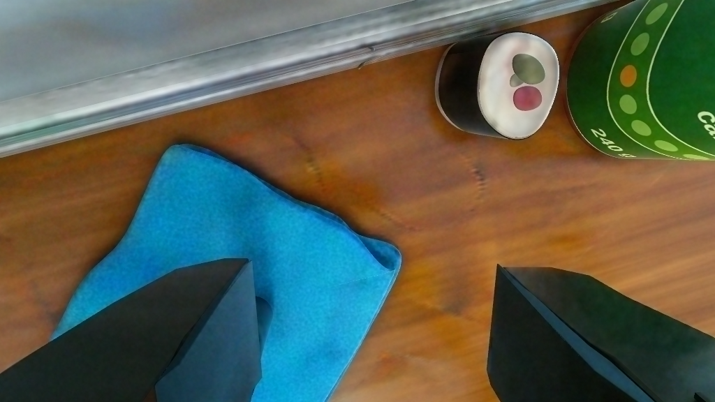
Ignoring sideways offset, the spot at pixel x=1, y=356 is ahead of the fingertips along the approach axis by 7.2 cm.
Looking down the gripper's axis, the fingertips are behind the spot at pixel x=510, y=155 by 10.6 cm.
The end effector reaches the spot at pixel x=653, y=40 with its fingertips after moving 9.1 cm to the right, 5.8 cm up and 6.8 cm forward.
For the fingers to line up with the spot at pixel x=1, y=356, the hand should shift 14.6 cm to the left.
Relative to the jaws, the side-to-side position of the spot at pixel x=510, y=155 is 6.3 cm to the right.
